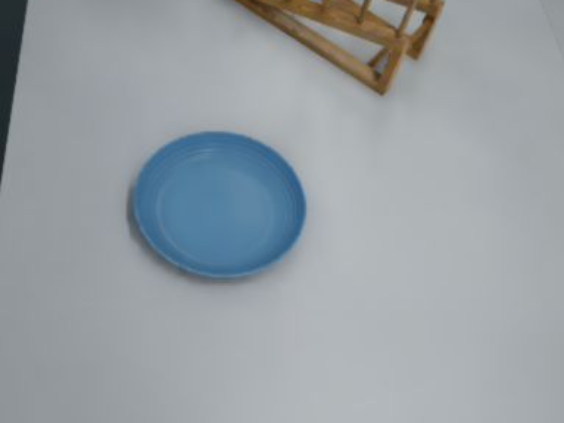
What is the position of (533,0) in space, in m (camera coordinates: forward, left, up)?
(1.116, -0.422, 0.353)

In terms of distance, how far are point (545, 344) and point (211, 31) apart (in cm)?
60.5

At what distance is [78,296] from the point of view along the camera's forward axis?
2.359 feet

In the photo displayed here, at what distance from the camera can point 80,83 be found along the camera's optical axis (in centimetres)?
86.9

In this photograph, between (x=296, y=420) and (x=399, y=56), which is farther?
(x=399, y=56)

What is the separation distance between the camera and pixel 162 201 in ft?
2.59

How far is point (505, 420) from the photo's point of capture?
720 mm

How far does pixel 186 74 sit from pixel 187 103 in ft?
0.17

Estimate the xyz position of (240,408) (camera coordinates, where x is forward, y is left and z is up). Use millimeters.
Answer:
(683, 42, -200)

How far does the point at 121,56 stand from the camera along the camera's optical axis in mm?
904

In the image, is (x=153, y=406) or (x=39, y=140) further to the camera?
(x=39, y=140)

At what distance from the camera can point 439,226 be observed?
84.2cm

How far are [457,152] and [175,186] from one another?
1.259 ft

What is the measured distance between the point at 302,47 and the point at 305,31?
0.075ft

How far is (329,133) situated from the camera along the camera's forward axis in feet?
2.93

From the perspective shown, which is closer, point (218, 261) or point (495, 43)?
point (218, 261)

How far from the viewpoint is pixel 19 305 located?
70.4cm

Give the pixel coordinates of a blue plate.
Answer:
(245, 210)

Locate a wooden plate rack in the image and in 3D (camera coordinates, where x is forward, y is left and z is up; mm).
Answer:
(360,18), at (885, -103, 254)
